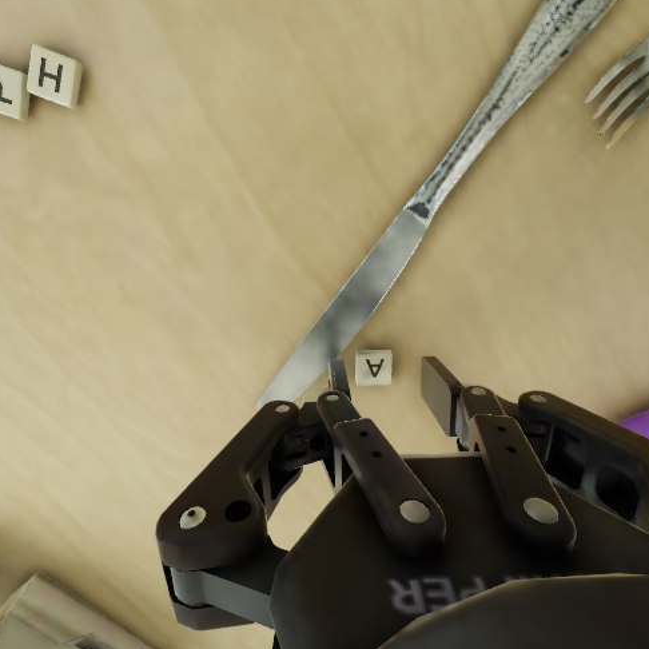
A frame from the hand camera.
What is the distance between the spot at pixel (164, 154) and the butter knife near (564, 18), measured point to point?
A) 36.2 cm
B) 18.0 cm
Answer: B) 18.0 cm
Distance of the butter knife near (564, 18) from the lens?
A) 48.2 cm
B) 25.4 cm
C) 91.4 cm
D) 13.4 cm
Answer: D) 13.4 cm
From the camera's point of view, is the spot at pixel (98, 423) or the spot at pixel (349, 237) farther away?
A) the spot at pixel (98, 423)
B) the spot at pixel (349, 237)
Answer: A) the spot at pixel (98, 423)
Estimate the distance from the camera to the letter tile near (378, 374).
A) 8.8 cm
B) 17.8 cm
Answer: B) 17.8 cm
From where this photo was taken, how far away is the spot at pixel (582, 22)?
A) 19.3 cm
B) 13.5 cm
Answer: B) 13.5 cm
